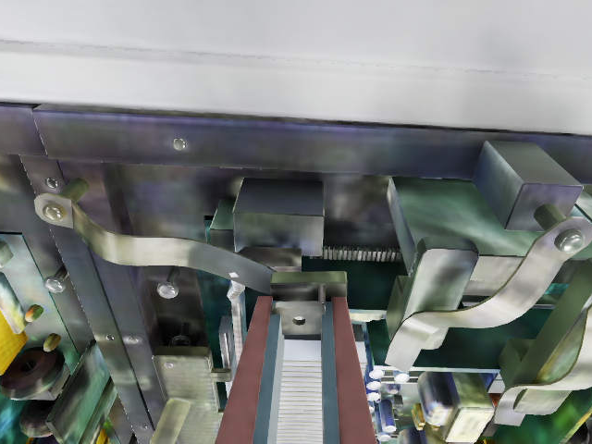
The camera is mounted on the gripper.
The nearer to the camera, of the surface at (487, 276) and the surface at (63, 268), is the surface at (487, 276).
Relative to the camera, the surface at (129, 339) sits at a depth of 19 cm.
From the lens, the black pallet @ (114, 188) is about 15 cm away.
